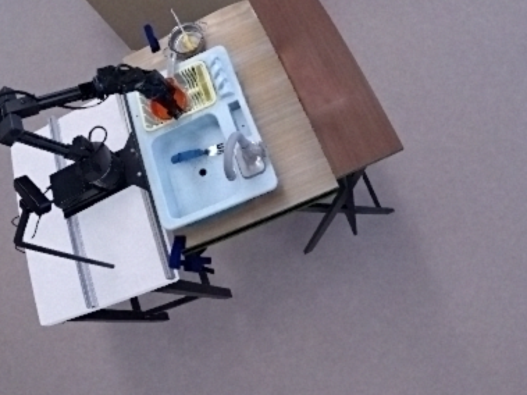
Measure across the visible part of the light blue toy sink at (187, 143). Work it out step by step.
Real size ≈ 26.7 cm
Opposite edges: (144, 163), (251, 116)
Size in the image = √((251 - 144)² + (163 - 116)²) = 117 px
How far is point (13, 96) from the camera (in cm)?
79.4
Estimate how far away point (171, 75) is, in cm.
108.1
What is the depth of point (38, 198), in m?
0.73
